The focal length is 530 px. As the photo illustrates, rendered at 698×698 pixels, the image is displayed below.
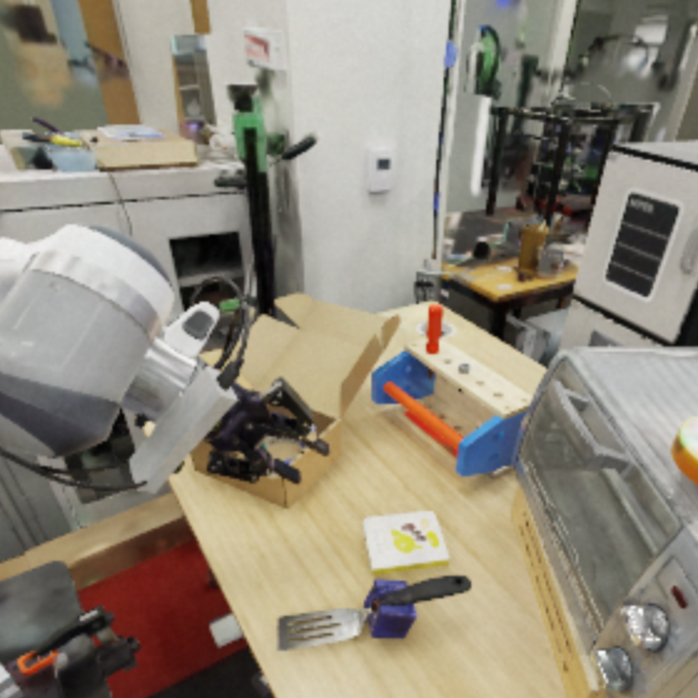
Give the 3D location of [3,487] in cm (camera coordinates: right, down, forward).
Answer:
(-98.3, 44.7, 163.2)

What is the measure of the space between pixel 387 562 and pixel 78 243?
459 millimetres

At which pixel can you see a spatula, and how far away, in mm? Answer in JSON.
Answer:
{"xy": [390, 607], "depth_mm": 529}

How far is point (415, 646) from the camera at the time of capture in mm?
531

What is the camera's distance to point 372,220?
1.80 m

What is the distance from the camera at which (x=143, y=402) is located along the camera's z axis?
530 millimetres

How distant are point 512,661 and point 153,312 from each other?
0.49 meters

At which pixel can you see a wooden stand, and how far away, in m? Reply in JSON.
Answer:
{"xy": [567, 651], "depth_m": 0.475}

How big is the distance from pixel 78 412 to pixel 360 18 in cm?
146.2

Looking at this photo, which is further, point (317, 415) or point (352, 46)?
point (352, 46)

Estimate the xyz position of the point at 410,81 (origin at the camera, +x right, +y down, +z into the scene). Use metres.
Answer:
(0.202, -0.698, 1.698)

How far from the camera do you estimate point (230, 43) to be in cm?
178.4

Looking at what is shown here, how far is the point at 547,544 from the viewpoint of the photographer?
561 mm

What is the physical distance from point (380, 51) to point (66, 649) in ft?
5.12

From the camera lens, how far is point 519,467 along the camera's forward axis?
2.227ft

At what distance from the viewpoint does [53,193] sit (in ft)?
4.67

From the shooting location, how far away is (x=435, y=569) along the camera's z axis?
2.061 ft
